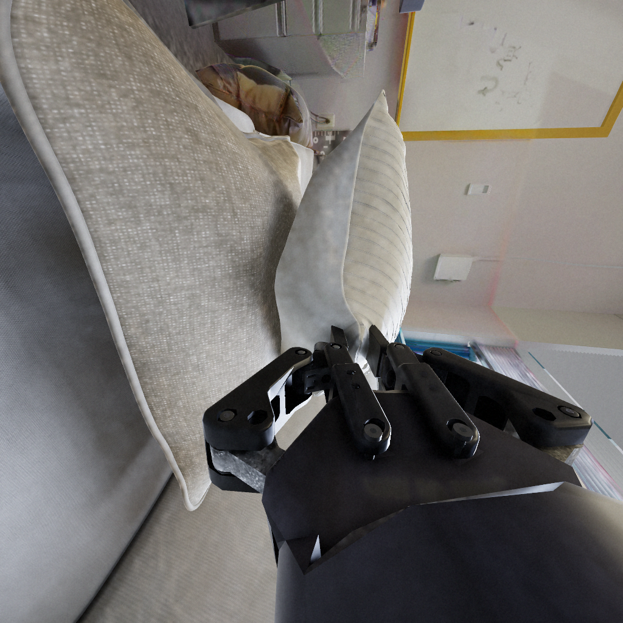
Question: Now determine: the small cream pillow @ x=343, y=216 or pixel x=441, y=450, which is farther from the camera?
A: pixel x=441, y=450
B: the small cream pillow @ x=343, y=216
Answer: B

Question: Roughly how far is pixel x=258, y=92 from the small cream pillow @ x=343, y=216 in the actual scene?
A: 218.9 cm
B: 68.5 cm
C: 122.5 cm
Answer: C

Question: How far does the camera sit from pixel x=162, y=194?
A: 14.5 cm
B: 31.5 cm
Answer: A

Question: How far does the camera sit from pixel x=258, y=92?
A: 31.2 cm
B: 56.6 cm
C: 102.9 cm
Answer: C

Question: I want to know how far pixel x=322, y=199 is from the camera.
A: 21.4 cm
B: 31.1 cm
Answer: A

